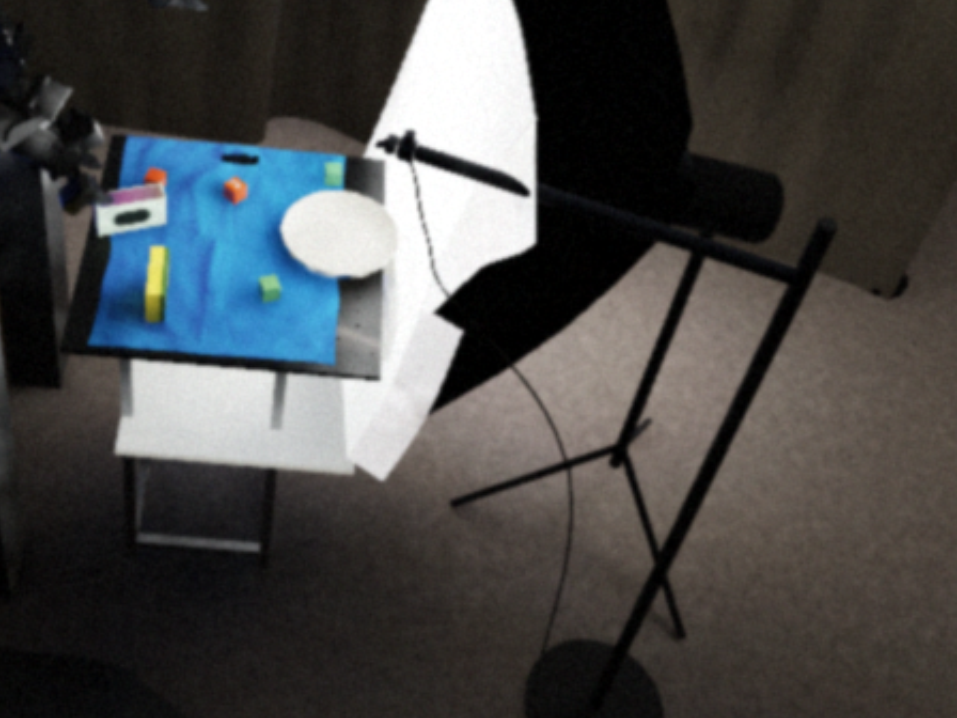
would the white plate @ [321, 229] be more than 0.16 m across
yes

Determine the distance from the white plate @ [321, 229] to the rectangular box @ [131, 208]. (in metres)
The distance separating the white plate @ [321, 229] and the rectangular box @ [131, 208] is roughly 0.32 m.

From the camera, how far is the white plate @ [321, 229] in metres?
From the viewpoint of this photo, the white plate @ [321, 229] is 2.32 m away.

